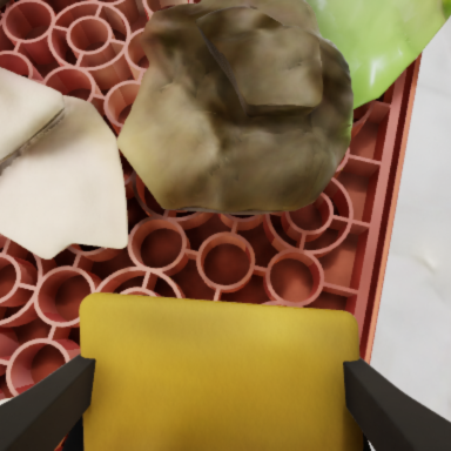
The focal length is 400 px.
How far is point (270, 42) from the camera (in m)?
0.17
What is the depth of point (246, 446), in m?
0.09
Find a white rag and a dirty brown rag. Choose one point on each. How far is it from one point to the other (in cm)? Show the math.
White rag: at (49, 190), depth ≈ 18.8 cm
Dirty brown rag: at (248, 127), depth ≈ 17.2 cm
Offset across the image ≈ 9.7 cm
Depth offset = 18.8 - 17.2 = 1.6 cm
Straight-line distance = √(offset across the image² + depth offset²) = √(9.7² + 1.6²) = 9.8 cm
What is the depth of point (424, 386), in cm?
79.2
